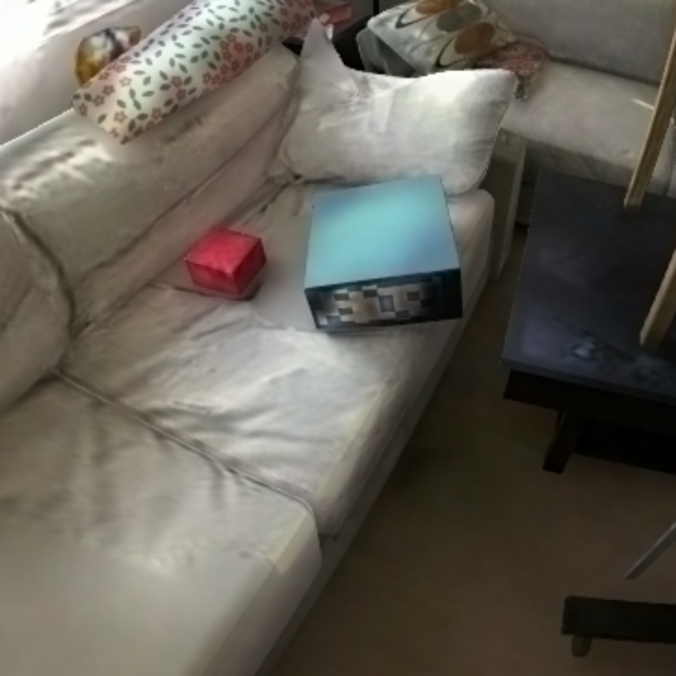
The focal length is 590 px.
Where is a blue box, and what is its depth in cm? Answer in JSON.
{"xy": [403, 309], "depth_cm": 102.7}
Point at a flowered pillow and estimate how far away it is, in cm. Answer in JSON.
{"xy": [188, 56], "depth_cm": 121.1}
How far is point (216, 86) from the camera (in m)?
1.29
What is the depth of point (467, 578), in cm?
102.6
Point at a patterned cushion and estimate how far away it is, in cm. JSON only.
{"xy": [428, 34], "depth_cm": 158.2}
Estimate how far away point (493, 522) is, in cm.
111.0
